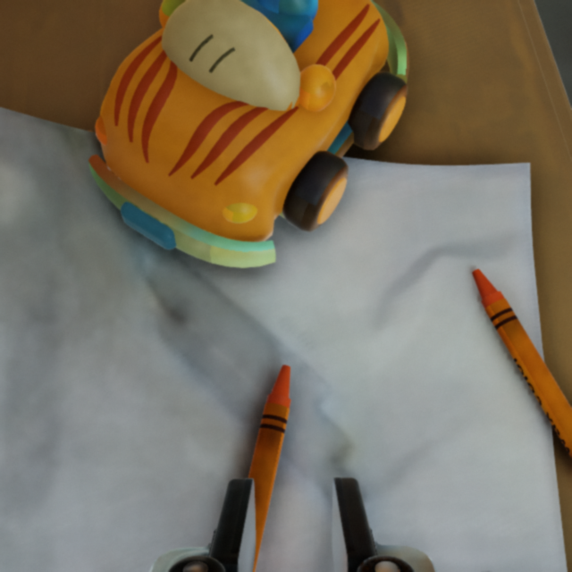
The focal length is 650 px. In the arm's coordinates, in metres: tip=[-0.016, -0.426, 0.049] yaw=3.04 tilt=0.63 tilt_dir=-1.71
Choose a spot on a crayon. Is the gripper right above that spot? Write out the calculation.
Crayon: pixel (267, 448)
Where the gripper would land: (289, 517)
Offset right in the image ≈ -0.007 m
Offset up in the image ≈ 0.019 m
Image right, in the arm's axes = (cos(yaw), sin(yaw)) = (cos(3.04), sin(3.04)) = (-0.995, 0.101)
Image up, in the arm's axes = (-sin(yaw), cos(yaw)) = (-0.101, -0.995)
Move = offset right × image right + offset up × image up = -0.007 × (-0.995, 0.101) + 0.019 × (-0.101, -0.995) = (0.005, -0.020) m
Target = tip + move = (-0.016, -0.426) + (0.005, -0.020) = (-0.011, -0.446) m
Distance to move = √(0.005² + (-0.020)²) = 0.021 m
Lined up (within 0.02 m)? 0.021 ≥ 0.02, so no
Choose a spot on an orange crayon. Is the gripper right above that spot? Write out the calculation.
Orange crayon: pixel (530, 371)
Where the gripper would land: (289, 517)
Offset right in the image ≈ 0.078 m
Offset up in the image ≈ 0.044 m
Image right, in the arm's axes = (cos(yaw), sin(yaw)) = (cos(3.04), sin(3.04)) = (-0.995, 0.101)
Image up, in the arm's axes = (-sin(yaw), cos(yaw)) = (-0.101, -0.995)
Move = offset right × image right + offset up × image up = 0.078 × (-0.995, 0.101) + 0.044 × (-0.101, -0.995) = (-0.082, -0.036) m
Target = tip + move = (-0.016, -0.426) + (-0.082, -0.036) = (-0.098, -0.462) m
Distance to move = √((-0.082)² + (-0.036)²) = 0.090 m
Lined up (within 0.02 m)? 0.090 ≥ 0.02, so no
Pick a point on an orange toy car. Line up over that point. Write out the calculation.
Orange toy car: pixel (189, 129)
Where the gripper would land: (289, 517)
Offset right in the image ≈ -0.031 m
Offset up in the image ≈ 0.107 m
Image right, in the arm's axes = (cos(yaw), sin(yaw)) = (cos(3.04), sin(3.04)) = (-0.995, 0.101)
Image up, in the arm's axes = (-sin(yaw), cos(yaw)) = (-0.101, -0.995)
Move = offset right × image right + offset up × image up = -0.031 × (-0.995, 0.101) + 0.107 × (-0.101, -0.995) = (0.020, -0.110) m
Target = tip + move = (-0.016, -0.426) + (0.020, -0.110) = (0.004, -0.536) m
Distance to move = √(0.020² + (-0.110)²) = 0.112 m
Lined up before the move (within 0.02 m)? 0.112 ≥ 0.02, so no
